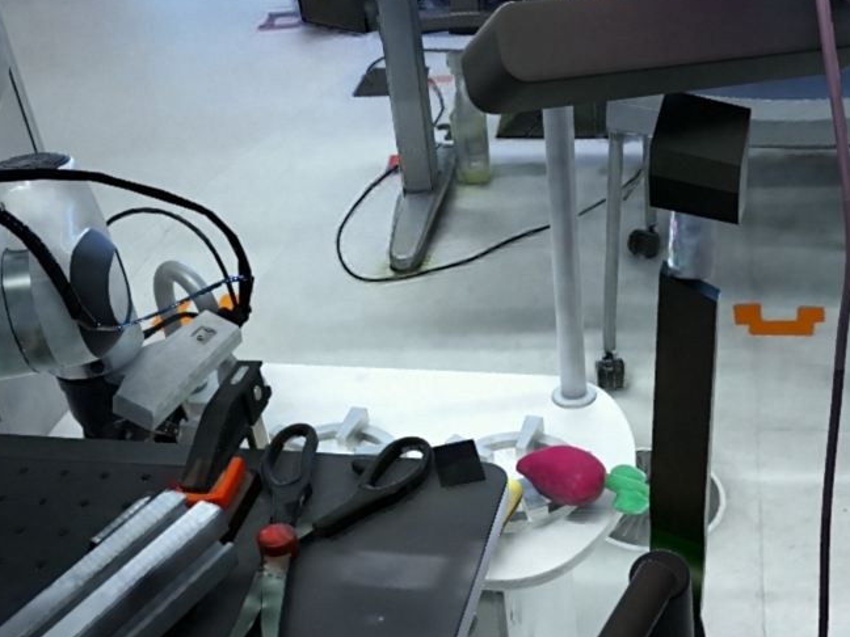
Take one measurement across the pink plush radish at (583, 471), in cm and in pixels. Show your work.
True span: about 4.7 cm
Endpoints: (579, 505), (587, 451)
Span in the image = sqrt((587 - 579)^2 + (505 - 451)^2) = 55 px
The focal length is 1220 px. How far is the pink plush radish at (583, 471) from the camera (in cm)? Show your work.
Depth = focal length * true span / span in the image = 1220 * 4.7 / 55 = 104.3 cm
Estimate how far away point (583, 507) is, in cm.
105.7
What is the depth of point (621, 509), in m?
1.000
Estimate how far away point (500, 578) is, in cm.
99.4
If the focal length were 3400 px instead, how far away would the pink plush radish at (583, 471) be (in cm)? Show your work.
Depth = focal length * true span / span in the image = 3400 * 4.7 / 55 = 290.5 cm
